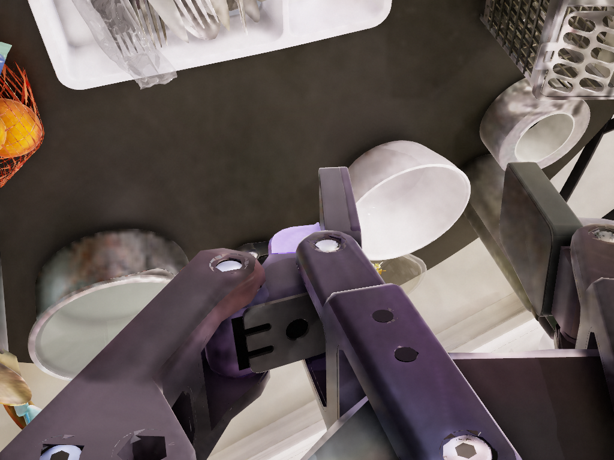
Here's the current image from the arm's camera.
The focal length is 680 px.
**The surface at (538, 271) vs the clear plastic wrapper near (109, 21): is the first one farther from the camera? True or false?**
false

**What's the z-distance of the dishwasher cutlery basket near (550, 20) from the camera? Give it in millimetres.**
around 575 millimetres

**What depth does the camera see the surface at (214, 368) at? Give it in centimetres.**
around 12.7 centimetres

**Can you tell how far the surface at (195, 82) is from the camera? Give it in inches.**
around 25.4 inches

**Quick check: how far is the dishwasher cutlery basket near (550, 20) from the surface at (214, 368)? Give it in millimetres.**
around 541 millimetres

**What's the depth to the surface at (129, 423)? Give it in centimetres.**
around 8.6 centimetres

